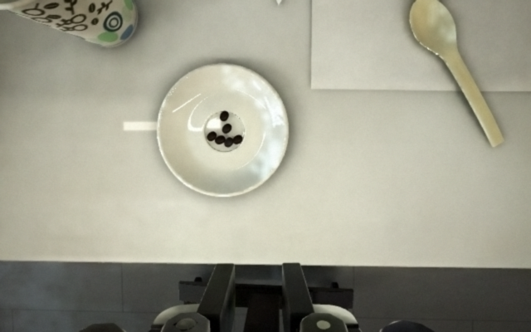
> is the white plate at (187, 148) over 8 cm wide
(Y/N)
Y
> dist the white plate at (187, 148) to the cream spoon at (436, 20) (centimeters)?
About 25.6 cm
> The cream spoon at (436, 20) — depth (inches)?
About 10.5 in
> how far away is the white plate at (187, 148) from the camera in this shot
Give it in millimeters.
About 282 mm
